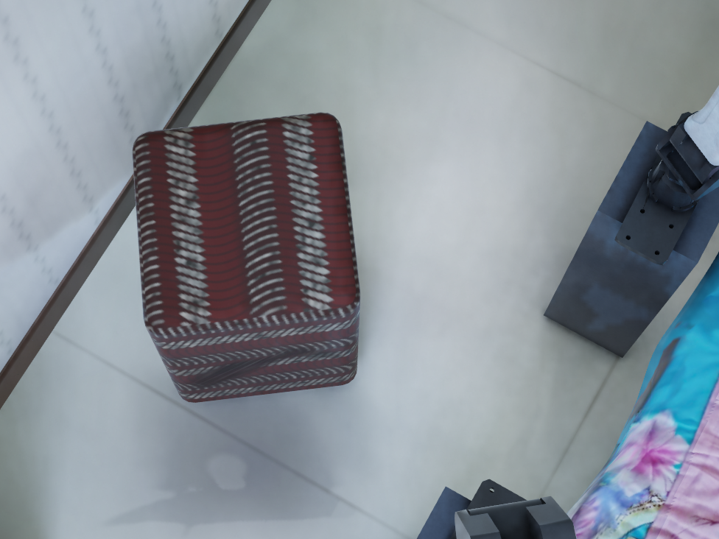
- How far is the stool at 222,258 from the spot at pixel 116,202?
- about 0.49m
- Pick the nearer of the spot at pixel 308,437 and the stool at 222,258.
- the stool at 222,258
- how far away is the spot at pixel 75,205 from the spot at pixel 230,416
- about 0.41m
